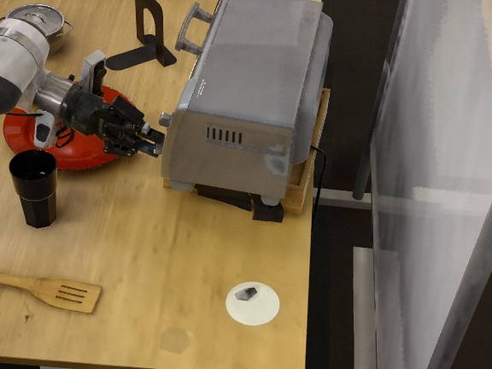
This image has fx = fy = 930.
How wide is the black cup from the gripper's point of view, in feet? Leave out the unit.
0.2

Could you tell me how far apart the black bookend @ (x=139, y=57) and the grey mini oven @ (x=232, y=85) really are, in feet? Leave out the unit.
1.6

What's nearer the camera in this picture, the wooden spatula or the black bookend?
wooden spatula

Work out how long the black cup is. I need it in feet. Leave out the unit.
0.5

